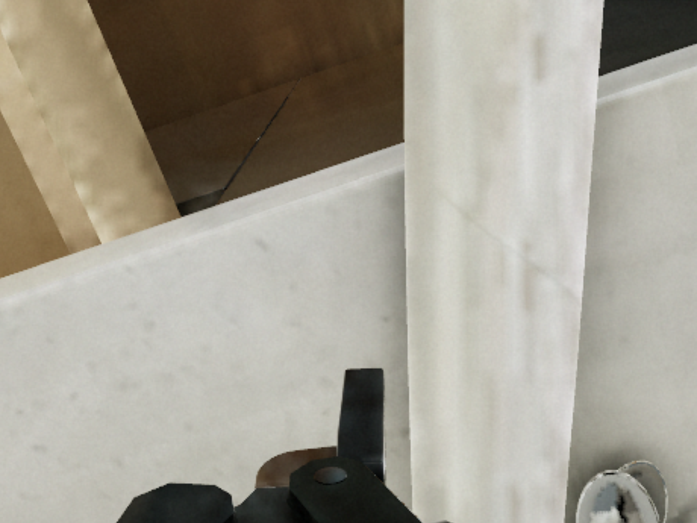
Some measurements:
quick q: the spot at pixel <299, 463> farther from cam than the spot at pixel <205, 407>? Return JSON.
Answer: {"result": false}
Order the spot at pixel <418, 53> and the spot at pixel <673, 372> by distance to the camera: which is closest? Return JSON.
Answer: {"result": "spot at pixel <418, 53>"}
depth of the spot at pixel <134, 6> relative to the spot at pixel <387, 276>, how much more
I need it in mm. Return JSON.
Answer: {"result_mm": 864}
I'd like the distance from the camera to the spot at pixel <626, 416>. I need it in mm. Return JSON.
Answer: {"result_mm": 261}
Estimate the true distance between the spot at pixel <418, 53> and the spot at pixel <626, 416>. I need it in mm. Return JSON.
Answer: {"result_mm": 129}
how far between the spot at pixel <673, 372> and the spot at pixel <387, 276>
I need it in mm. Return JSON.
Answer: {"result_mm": 91}
